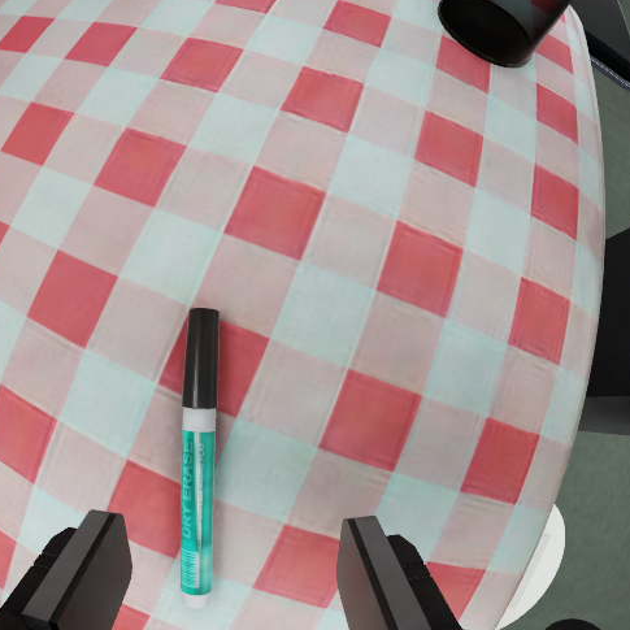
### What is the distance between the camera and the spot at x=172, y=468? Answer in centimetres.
roughly 17.5 centimetres

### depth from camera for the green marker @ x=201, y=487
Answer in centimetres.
roughly 16.2 centimetres

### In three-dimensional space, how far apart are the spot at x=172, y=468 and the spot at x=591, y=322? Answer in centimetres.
roughly 25.3 centimetres

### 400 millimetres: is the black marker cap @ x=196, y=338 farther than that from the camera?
no

